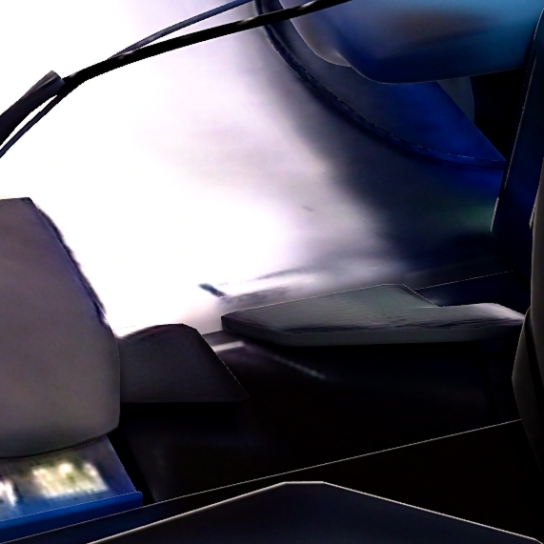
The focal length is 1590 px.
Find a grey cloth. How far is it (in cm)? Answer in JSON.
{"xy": [363, 307], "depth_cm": 114.6}
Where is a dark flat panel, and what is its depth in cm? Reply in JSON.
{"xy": [180, 371], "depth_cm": 108.6}
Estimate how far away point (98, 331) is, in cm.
110.2
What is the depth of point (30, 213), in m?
1.200
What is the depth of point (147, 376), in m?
1.078
